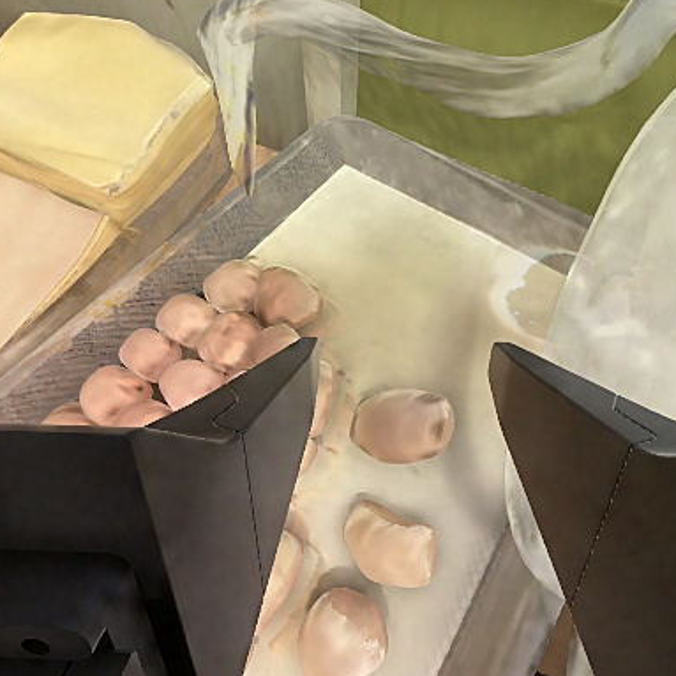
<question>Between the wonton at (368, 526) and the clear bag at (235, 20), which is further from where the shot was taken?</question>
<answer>The clear bag.</answer>
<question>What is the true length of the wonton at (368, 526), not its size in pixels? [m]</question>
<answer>About 0.044 m.</answer>
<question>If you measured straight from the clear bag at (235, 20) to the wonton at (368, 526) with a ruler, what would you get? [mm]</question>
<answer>About 268 mm.</answer>
